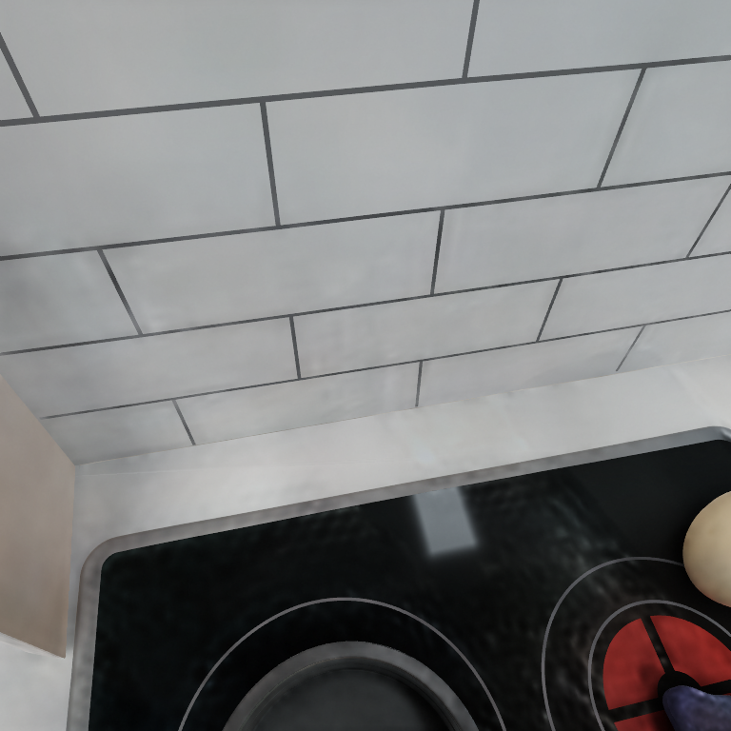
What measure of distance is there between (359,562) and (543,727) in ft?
0.252

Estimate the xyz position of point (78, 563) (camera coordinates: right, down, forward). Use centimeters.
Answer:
(-10.6, 7.3, 20.8)

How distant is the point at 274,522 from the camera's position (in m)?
0.214

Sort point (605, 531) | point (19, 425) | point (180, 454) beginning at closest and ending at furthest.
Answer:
point (19, 425) → point (605, 531) → point (180, 454)

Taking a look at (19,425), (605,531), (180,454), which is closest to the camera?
(19,425)

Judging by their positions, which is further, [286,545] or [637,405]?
[637,405]

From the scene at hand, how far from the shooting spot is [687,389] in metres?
0.258

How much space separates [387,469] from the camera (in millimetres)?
232

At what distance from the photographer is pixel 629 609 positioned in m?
0.196

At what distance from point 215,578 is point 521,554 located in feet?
0.366

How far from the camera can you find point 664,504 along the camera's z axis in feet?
0.721

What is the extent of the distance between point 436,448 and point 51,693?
0.160m

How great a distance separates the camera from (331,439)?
24.0cm

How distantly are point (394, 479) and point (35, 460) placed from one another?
13.2 cm

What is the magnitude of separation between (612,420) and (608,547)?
0.061 meters

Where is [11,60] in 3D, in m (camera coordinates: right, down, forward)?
(-0.070, -0.061, 0.112)

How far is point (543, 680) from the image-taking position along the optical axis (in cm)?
18.3

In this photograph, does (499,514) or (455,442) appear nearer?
(499,514)

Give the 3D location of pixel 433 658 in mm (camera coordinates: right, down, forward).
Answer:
(23, 97, 186)

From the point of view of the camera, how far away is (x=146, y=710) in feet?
0.579

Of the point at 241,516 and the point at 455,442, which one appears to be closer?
the point at 241,516

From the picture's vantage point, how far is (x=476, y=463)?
0.234 m

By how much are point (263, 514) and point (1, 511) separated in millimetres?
85
